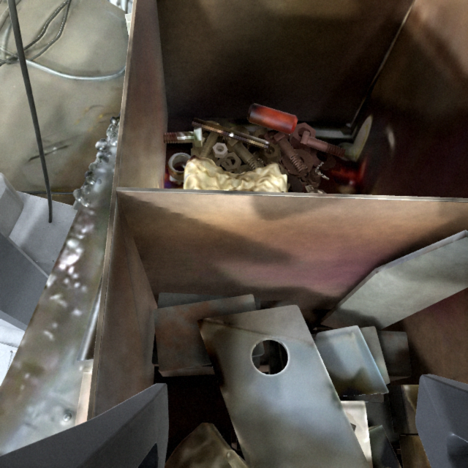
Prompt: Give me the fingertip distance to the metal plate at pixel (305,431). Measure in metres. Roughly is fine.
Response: 0.10

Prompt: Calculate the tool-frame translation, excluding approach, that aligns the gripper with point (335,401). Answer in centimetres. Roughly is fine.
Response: right 3 and down 5

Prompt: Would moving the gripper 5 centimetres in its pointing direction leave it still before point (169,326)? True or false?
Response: True

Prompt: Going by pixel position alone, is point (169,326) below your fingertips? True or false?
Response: False

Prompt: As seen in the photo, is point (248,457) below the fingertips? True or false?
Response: True

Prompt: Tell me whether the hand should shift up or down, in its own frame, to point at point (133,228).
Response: up

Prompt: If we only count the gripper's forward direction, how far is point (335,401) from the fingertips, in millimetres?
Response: 82

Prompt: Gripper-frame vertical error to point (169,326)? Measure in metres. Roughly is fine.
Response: down 0.03

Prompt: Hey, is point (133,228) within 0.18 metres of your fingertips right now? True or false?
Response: True

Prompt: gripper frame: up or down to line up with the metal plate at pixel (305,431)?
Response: down

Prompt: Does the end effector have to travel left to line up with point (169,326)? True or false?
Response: True

